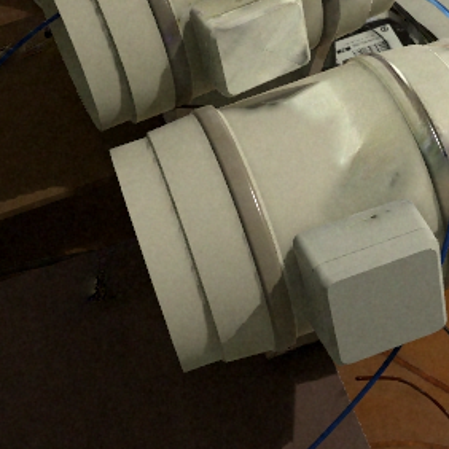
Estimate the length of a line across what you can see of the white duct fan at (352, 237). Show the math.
Physical span ≈ 21.8 cm
Endpoints: (299, 79), (389, 348)
Span in the image = sqrt((389 - 299)^2 + (348 - 79)^2) = 284 px
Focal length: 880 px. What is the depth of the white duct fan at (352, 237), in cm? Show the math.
Depth = focal length * physical span / span in the image = 880 * 21.8 / 284 = 67.5 cm
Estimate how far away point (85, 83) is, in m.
0.950
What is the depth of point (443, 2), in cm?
135.6
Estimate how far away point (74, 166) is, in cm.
94.9
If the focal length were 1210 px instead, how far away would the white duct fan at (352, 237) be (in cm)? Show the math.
Depth = focal length * physical span / span in the image = 1210 * 21.8 / 284 = 92.9 cm
